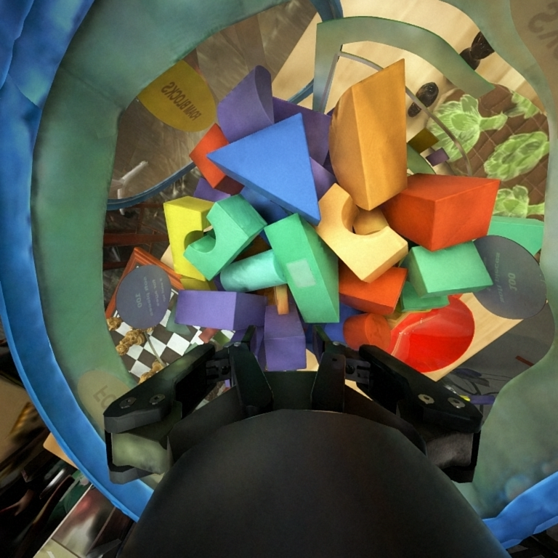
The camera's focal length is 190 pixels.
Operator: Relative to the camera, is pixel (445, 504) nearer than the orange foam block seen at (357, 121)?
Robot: yes
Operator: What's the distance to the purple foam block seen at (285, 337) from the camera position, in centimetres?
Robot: 17.2 centimetres
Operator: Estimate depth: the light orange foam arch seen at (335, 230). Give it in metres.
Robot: 0.153 metres
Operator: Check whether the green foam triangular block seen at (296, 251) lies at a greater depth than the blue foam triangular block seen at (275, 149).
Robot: yes
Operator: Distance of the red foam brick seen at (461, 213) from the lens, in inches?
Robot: 4.7 inches
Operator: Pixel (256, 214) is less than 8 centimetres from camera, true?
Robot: no
